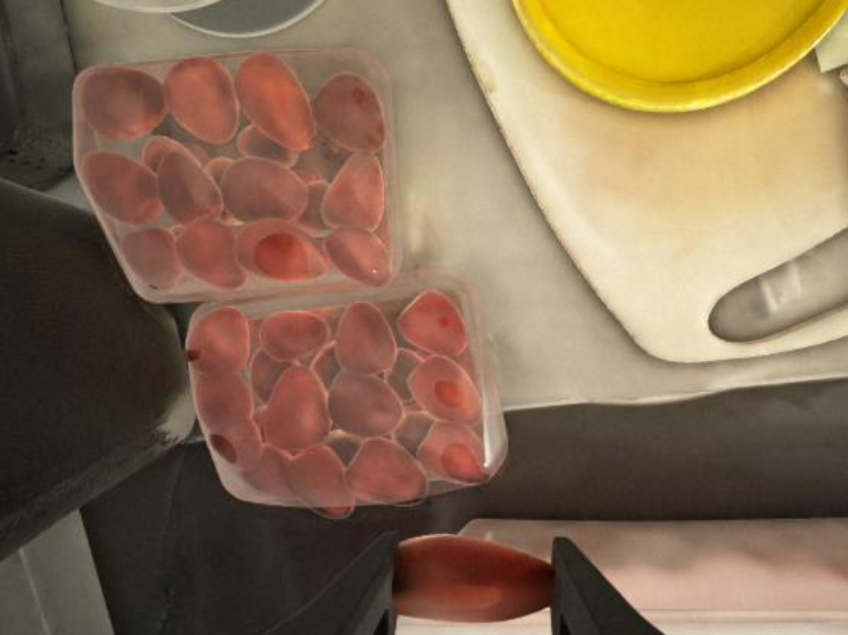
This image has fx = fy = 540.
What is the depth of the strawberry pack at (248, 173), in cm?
24.3
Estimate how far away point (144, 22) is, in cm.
28.3
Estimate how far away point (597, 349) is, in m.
0.293
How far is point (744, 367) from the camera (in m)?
0.288
